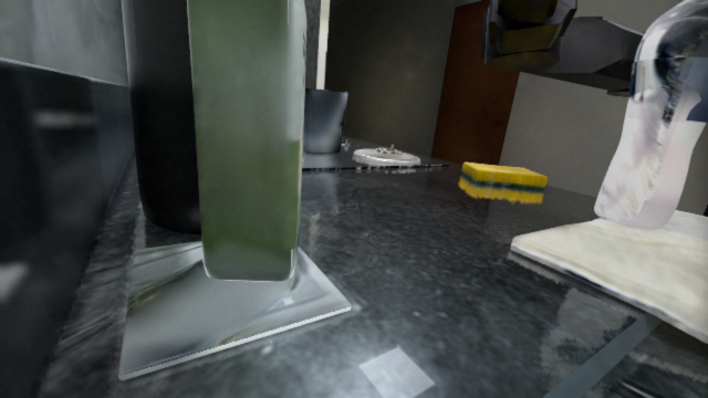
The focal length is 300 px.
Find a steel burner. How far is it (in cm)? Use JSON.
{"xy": [388, 154], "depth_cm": 58.9}
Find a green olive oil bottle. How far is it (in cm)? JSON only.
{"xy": [254, 74], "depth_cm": 12.6}
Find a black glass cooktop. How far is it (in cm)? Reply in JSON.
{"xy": [312, 165], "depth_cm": 47.0}
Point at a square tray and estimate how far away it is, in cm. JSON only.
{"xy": [170, 330], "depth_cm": 12.1}
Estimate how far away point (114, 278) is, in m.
0.157
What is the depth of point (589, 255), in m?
0.226
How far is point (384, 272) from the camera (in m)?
0.187
